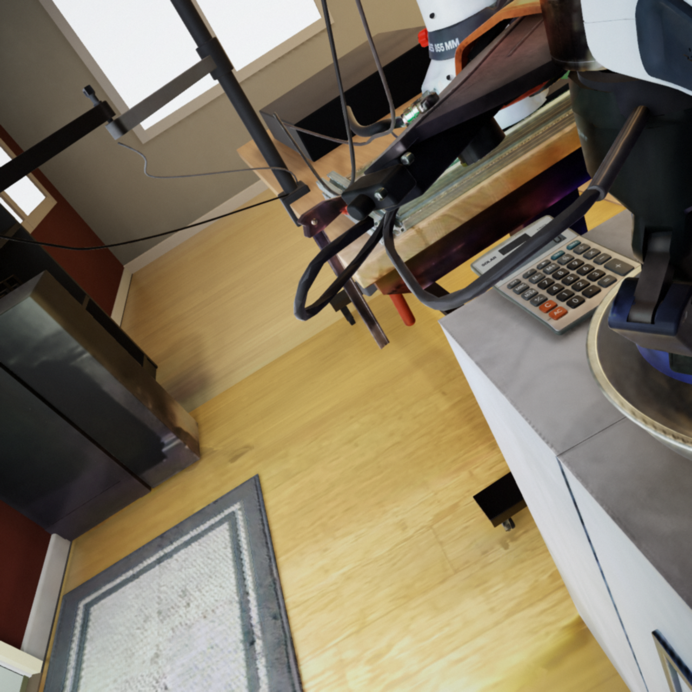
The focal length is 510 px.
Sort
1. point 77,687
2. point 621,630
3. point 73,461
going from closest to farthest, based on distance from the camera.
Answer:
point 621,630 < point 77,687 < point 73,461

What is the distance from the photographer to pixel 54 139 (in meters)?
0.655

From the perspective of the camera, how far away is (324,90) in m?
1.236

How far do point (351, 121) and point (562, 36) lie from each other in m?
0.800

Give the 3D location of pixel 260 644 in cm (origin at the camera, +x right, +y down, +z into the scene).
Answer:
(-20.4, 71.3, 122.9)

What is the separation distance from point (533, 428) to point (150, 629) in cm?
142.1

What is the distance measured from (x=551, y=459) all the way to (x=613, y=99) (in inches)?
11.48

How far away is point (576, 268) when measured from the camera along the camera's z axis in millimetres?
494

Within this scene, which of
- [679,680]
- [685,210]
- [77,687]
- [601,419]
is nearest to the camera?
[685,210]

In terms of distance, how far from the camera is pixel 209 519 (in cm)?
163.3

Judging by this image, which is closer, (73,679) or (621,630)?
(621,630)

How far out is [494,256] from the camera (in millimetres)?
553

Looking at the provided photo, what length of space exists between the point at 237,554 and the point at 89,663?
498mm

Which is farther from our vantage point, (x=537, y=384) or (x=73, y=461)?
(x=73, y=461)

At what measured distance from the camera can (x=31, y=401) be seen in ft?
5.256

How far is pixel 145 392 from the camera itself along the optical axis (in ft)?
5.907

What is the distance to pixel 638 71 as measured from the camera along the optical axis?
6.01 inches

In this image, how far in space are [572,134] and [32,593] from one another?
194.1 centimetres

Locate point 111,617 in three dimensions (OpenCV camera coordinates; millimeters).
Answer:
(-693, 802, 1522)

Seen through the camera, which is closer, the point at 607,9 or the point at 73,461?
the point at 607,9

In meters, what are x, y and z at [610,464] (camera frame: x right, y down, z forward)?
(0.181, 0.081, 0.352)

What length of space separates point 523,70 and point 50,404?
1786 mm

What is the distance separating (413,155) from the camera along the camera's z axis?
0.678 ft
